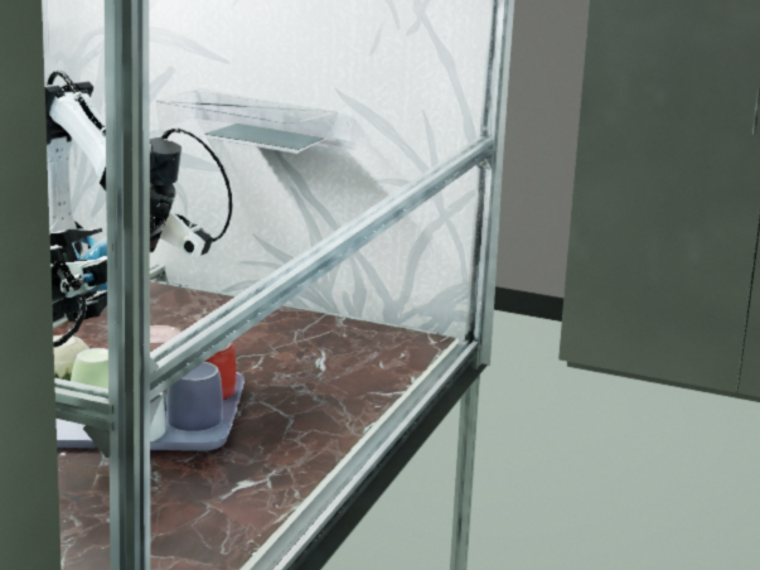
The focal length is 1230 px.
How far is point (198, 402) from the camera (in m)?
1.937
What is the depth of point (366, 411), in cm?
206.2
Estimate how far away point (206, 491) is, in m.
1.783
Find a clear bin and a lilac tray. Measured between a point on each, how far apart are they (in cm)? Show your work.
Clear bin: pixel (207, 107), depth ≈ 253.5 cm
Lilac tray: pixel (206, 440), depth ≈ 192.4 cm
Difference in the image plane ≈ 58.2 cm
Depth difference = 253.5 − 192.4 = 61.1 cm
Distance = √(difference in the image plane² + depth difference²) = √(58.2² + 61.1²) = 84.4 cm
